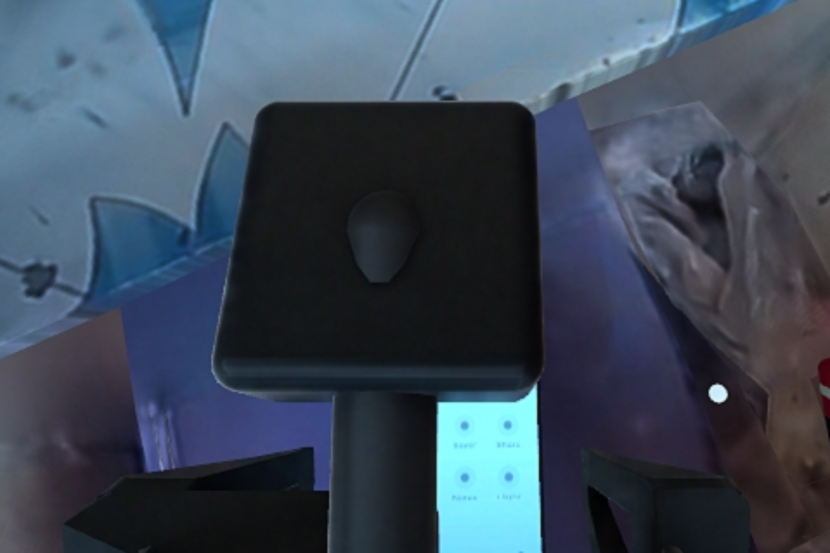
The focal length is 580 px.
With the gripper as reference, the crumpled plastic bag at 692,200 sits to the right.
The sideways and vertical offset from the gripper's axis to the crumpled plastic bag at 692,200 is 10.2 cm right and 8.6 cm up.
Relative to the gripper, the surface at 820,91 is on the right.
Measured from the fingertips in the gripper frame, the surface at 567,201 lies 4.7 cm right, 8.6 cm up and 5.6 cm forward.
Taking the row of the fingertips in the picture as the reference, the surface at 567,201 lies above it.
